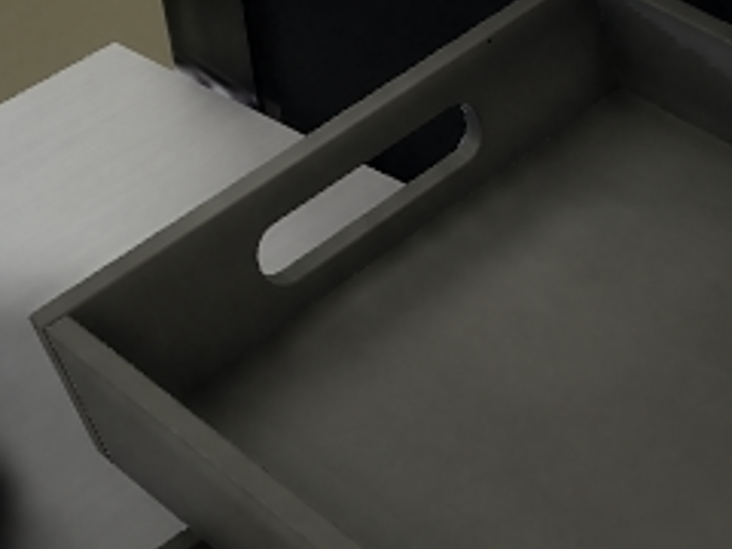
depth reading for point <111, 230>: 27.4 inches.
point <44, 288> observed depth: 26.4 inches.
depth of point <712, 10>: 21.4 inches.
nearer the camera, point <614, 230> or point <126, 178>: Point <614, 230>.
camera-to-point <635, 157> distance: 20.8 inches.
point <626, 10> observed depth: 20.8 inches.
